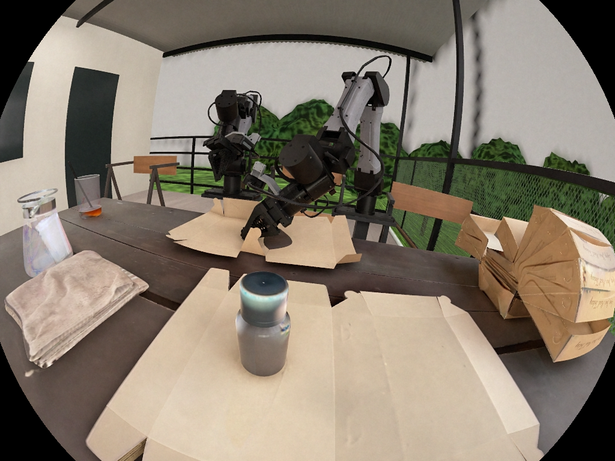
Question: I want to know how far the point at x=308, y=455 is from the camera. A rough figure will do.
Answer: It's roughly 9 cm from the lens.

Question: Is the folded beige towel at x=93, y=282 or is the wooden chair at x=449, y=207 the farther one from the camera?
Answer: The wooden chair, by depth.

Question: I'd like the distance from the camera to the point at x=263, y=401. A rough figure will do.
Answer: It's about 13 cm away.

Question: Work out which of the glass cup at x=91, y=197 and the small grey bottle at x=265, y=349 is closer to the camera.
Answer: The small grey bottle is nearer.

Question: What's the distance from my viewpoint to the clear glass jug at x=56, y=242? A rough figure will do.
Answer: 20 cm.

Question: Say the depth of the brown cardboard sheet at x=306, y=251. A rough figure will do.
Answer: 43 cm from the camera.

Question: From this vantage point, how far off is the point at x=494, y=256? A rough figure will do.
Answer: Looks like 31 cm.

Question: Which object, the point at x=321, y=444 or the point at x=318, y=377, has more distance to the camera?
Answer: It would be the point at x=318, y=377.

